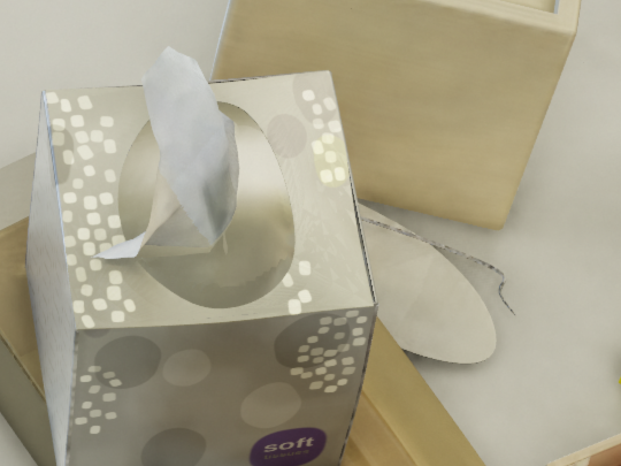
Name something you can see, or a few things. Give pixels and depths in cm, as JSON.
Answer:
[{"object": "tissue box", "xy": [263, 337], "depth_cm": 136.4}]

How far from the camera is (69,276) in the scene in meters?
1.350

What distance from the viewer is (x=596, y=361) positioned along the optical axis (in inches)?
62.36

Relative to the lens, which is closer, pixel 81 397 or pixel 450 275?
pixel 81 397

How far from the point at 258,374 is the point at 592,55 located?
0.354 m

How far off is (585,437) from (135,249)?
305mm

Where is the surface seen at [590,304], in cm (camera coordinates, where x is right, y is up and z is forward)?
(12.1, -3.1, 160.1)

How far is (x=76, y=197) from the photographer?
137.0 cm

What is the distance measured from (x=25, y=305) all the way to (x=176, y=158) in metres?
0.172

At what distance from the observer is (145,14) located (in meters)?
1.648

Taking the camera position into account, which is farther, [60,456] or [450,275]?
[450,275]

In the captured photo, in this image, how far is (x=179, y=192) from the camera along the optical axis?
134.6 centimetres

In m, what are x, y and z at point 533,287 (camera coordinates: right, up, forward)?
(0.096, -0.023, 1.601)

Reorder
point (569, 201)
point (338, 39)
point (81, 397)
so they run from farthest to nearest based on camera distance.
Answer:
point (569, 201)
point (338, 39)
point (81, 397)

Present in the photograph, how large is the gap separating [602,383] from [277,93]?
249 millimetres

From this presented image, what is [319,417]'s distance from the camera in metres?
1.427

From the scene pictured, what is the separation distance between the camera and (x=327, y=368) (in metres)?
1.395

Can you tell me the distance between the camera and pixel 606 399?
1.574 m
